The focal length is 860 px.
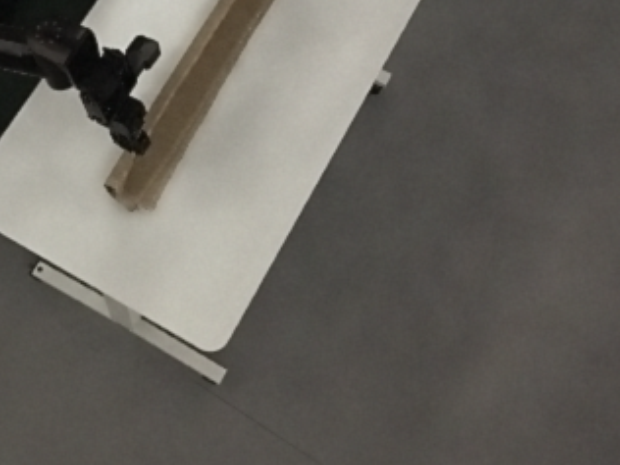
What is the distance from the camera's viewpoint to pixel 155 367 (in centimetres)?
235.5

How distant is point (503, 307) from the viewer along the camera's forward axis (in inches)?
100.88

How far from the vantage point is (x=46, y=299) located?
2.364 m

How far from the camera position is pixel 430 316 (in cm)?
252.1

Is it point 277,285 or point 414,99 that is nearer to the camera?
point 277,285

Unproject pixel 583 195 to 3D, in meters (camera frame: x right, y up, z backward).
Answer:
(0.773, 0.112, -2.708)

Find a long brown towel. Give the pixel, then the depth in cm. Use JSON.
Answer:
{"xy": [179, 126], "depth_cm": 172.0}

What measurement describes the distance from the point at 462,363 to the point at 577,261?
45.7cm

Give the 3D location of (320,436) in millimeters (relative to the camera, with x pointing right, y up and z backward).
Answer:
(22, -539, -2371)

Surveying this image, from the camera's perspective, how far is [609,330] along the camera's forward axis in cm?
258.7

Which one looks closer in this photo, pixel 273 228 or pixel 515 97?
pixel 273 228

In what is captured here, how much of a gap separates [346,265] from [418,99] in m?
0.586

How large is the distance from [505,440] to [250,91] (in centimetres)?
123.4

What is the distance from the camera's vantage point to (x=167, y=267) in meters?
1.636

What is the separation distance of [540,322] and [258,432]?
0.839 meters

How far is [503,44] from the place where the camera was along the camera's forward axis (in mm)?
2836

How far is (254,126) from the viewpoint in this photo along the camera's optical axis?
5.748 ft

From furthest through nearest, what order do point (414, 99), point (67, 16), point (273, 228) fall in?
point (414, 99)
point (67, 16)
point (273, 228)
